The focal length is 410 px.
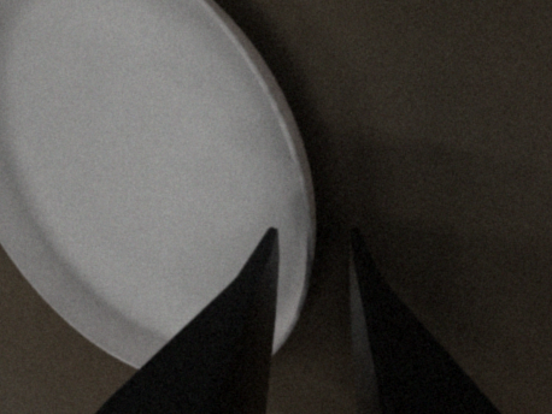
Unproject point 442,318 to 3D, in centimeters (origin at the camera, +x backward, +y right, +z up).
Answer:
(-13.6, 5.8, -3.7)

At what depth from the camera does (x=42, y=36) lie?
0.17 metres

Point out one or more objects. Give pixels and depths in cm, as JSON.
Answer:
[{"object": "plate", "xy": [104, 146], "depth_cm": 18.4}]

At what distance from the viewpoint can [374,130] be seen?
0.396 ft

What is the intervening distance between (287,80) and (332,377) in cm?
12.2

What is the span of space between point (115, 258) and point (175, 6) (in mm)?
126

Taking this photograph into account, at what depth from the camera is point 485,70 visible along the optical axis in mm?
97

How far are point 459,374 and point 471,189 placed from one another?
5.6cm

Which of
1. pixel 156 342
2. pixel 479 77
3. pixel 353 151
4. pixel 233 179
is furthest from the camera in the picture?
pixel 156 342

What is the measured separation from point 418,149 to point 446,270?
0.135 ft

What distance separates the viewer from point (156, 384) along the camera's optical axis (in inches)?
3.28

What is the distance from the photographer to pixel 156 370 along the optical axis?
8.6 cm

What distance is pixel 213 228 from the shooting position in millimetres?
171

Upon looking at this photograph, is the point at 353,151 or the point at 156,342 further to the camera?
the point at 156,342

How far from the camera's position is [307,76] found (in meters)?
0.12

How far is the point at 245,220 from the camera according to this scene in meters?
0.16

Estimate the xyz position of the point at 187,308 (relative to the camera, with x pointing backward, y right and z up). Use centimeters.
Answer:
(-20.2, -3.7, -4.4)
